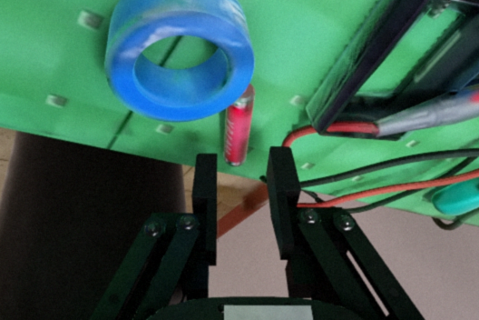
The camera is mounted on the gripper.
1. How far left/right must the TCP travel to sit in line with the red battery? [cm]
left 0.3
2. How far to the left or right of where the gripper is pointing is the red probe cable near (x=396, y=187)? [cm]
right 8.9
3. If you want to line up with the grey multimeter probe near (x=452, y=115), is it a left or a right move?
right
4. How far apart sideways are the gripper tips and the point at (x=474, y=198), and in what direction? [cm]
right 14.3
5. Give me the side offset to the point at (x=232, y=156), measured from the fingertips. [cm]
left 0.3
